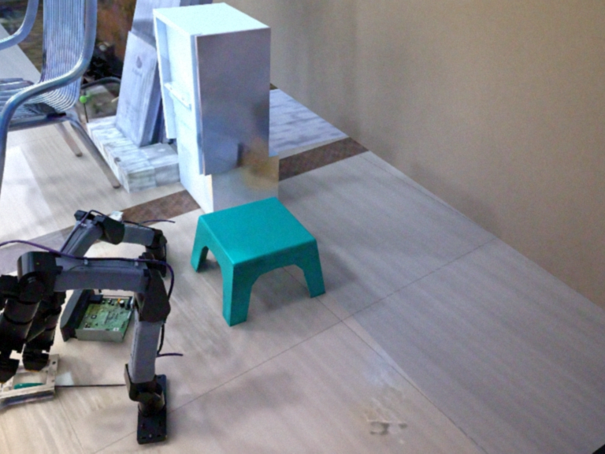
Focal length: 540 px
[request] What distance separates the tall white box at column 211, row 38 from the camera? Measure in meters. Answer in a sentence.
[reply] The range from the camera to the tall white box at column 211, row 38 is 1.68 meters.
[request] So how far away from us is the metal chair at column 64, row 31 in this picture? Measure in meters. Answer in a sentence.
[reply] The depth of the metal chair at column 64, row 31 is 2.00 meters.
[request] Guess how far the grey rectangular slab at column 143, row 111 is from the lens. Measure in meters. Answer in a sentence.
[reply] Relative to the camera, the grey rectangular slab at column 143, row 111 sits at a depth of 2.34 meters.
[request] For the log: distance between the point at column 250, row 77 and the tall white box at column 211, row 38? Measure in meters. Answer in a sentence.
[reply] distance from the point at column 250, row 77 to the tall white box at column 211, row 38 is roughly 0.20 meters
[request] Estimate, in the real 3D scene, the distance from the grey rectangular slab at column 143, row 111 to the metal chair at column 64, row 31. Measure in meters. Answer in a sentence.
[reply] Measured point to point, the grey rectangular slab at column 143, row 111 and the metal chair at column 64, row 31 are 0.45 meters apart.
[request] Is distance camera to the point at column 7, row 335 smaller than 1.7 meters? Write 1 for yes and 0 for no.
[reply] 1
